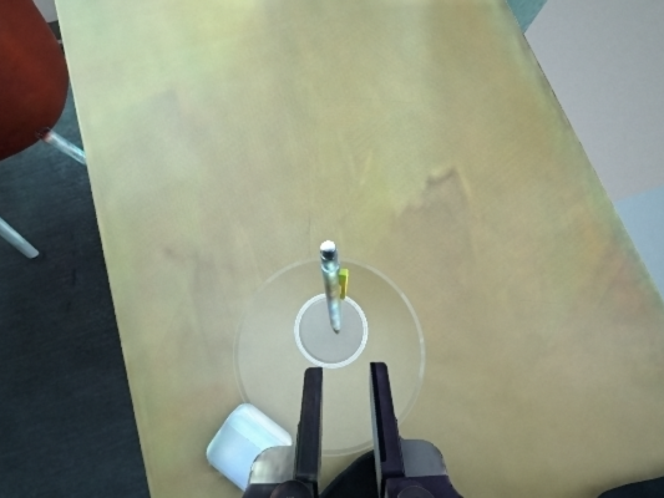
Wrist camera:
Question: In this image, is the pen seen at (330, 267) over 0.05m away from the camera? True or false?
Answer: True.

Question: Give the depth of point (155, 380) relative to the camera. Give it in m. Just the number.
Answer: 0.247

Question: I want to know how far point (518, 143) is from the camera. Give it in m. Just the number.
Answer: 0.282

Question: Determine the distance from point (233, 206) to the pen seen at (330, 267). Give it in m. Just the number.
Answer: 0.174

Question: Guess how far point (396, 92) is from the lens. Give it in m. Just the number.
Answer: 0.293

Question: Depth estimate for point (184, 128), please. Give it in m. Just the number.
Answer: 0.288

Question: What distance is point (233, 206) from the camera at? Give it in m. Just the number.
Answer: 0.273

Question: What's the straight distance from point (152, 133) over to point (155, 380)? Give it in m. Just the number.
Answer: 0.224

